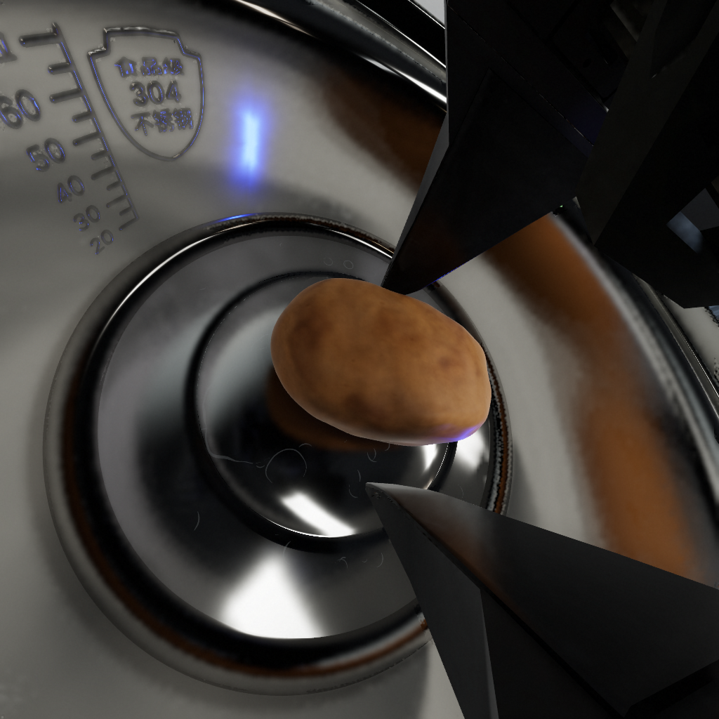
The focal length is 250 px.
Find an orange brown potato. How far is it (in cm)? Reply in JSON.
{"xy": [349, 347], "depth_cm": 7.3}
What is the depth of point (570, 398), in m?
0.120
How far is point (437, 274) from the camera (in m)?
0.099
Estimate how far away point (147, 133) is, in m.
0.074
